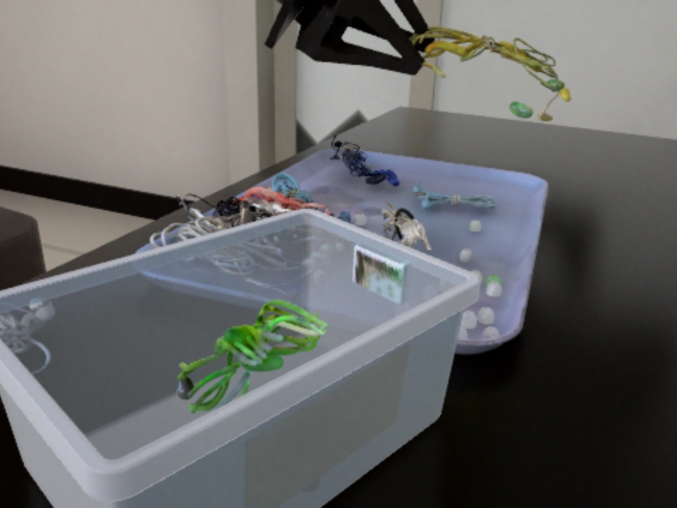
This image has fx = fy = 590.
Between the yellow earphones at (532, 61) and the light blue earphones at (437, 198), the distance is 0.176 metres.
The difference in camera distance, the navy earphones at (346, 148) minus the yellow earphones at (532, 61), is 0.235 metres.
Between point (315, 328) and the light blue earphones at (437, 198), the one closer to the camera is point (315, 328).
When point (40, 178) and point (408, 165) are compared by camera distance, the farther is point (40, 178).
